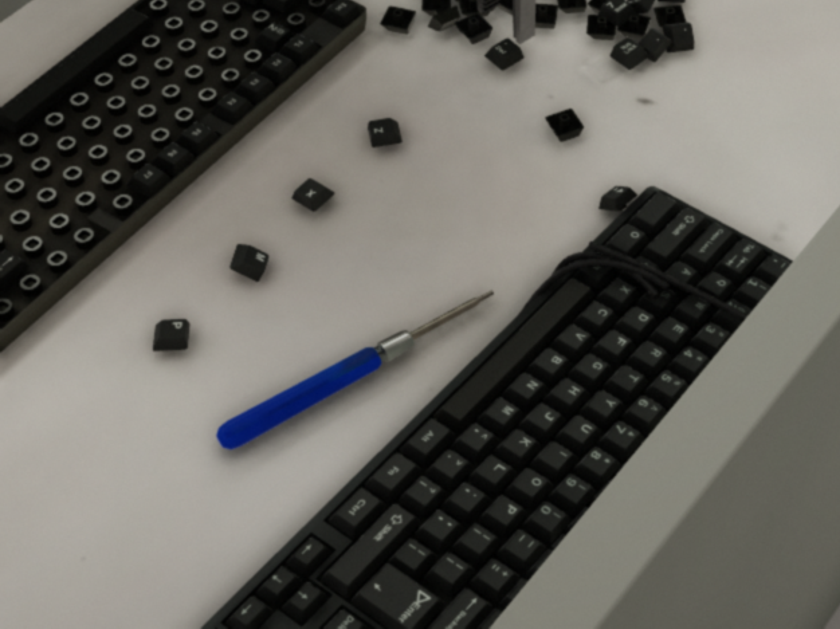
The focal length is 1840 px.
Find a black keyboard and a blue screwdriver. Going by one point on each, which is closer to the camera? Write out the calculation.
Black keyboard: at (102, 110), depth ≈ 110.9 cm
Blue screwdriver: at (346, 374), depth ≈ 98.2 cm
Depths: 98.2 < 110.9
Closer to the camera: blue screwdriver
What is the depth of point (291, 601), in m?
0.882
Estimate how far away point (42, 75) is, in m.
1.120
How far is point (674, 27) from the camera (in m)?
1.178
